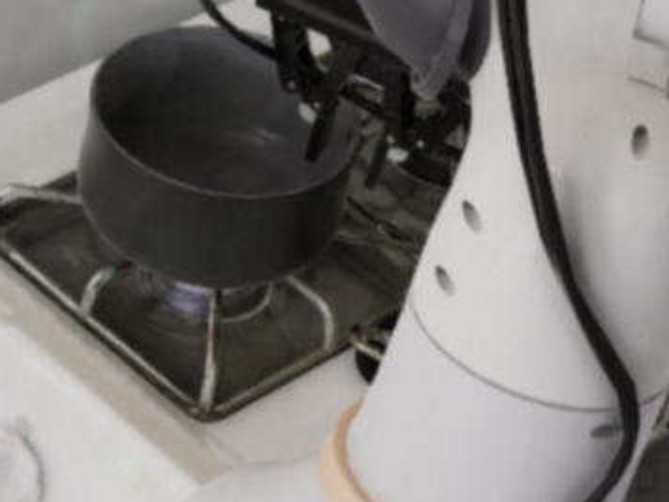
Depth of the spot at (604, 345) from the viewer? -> 1.14 m or so.
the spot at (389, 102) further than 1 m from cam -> Yes.
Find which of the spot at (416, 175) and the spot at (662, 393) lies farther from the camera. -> The spot at (416, 175), I'd say.
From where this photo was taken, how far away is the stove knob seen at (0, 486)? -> 1.83 m or so.
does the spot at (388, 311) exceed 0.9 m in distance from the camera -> Yes.
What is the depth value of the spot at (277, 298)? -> It's 1.93 m away.
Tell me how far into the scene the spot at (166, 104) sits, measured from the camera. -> Its depth is about 1.93 m.
